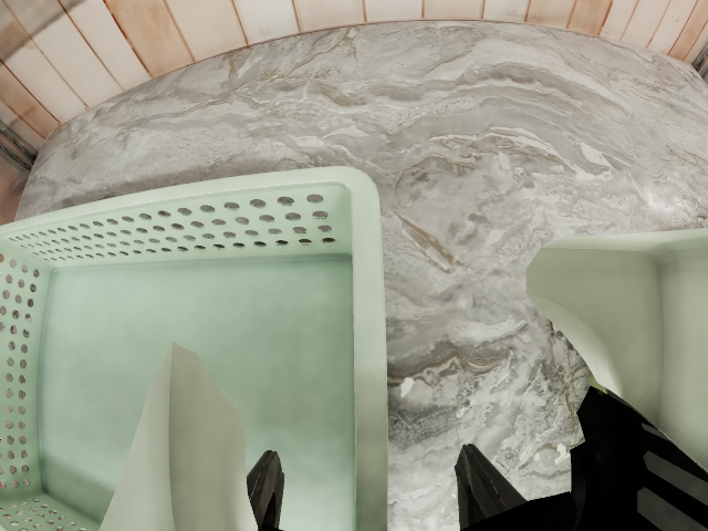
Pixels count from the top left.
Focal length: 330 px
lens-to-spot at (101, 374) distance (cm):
20.5
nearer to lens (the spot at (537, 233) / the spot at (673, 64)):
spot at (537, 233)
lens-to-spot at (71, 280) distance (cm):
23.6
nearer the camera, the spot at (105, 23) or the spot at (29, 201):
spot at (105, 23)
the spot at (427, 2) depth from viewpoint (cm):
29.5
